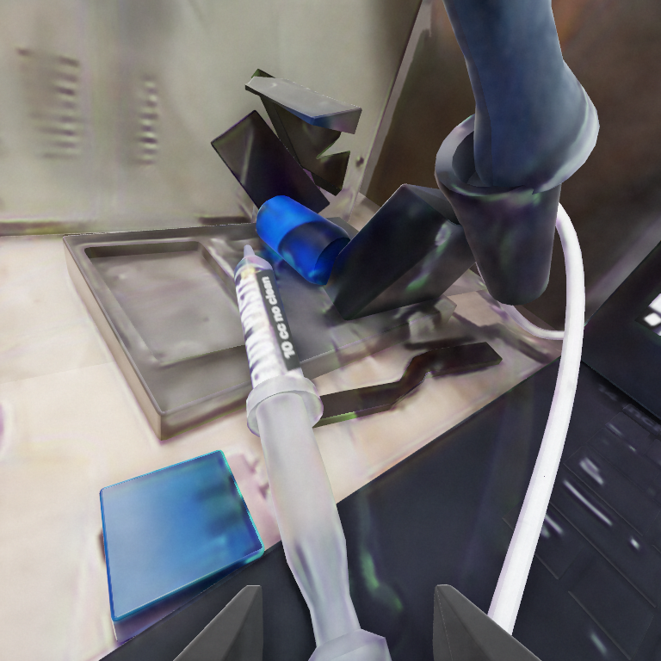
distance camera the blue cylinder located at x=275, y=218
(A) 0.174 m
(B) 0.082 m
A
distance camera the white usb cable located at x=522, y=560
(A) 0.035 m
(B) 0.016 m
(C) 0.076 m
C
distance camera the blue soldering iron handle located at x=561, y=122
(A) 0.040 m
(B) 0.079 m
B
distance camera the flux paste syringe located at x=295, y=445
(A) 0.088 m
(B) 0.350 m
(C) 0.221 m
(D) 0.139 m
A
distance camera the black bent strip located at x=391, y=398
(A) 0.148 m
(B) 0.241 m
A
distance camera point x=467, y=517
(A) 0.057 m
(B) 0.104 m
B
